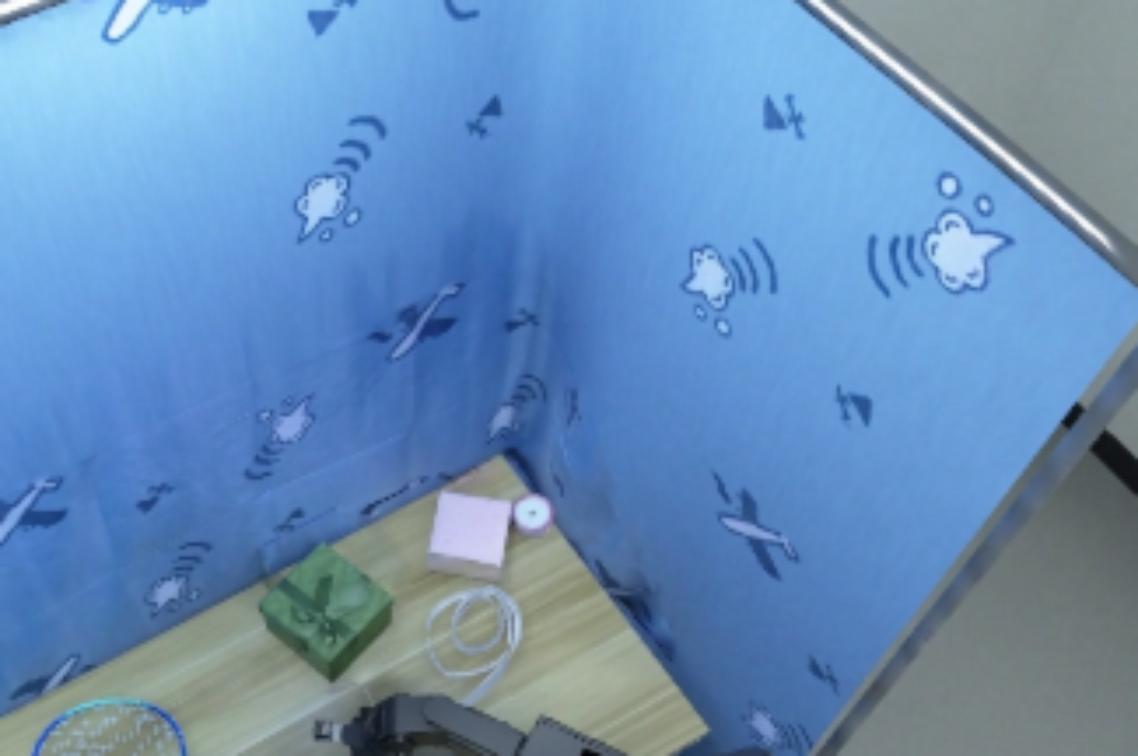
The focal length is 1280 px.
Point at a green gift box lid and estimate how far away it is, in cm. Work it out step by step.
Location: (355, 603)
Endpoints: (291, 639), (360, 570)
Size in the image = sqrt((360 - 291)**2 + (639 - 570)**2) = 98 px
Actual size ~ 16.0 cm
Distance from the camera = focal length * actual size / size in the image = 1280 * 16.0 / 98 = 209.0 cm
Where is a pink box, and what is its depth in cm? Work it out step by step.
Location: (456, 533)
Endpoints: (461, 577), (475, 497)
Size in the image = sqrt((475 - 461)**2 + (577 - 497)**2) = 81 px
Actual size ~ 13.7 cm
Distance from the camera = focal length * actual size / size in the image = 1280 * 13.7 / 81 = 216.5 cm
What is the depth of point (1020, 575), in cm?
297.0
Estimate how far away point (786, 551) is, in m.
1.607
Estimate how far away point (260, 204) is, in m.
1.478
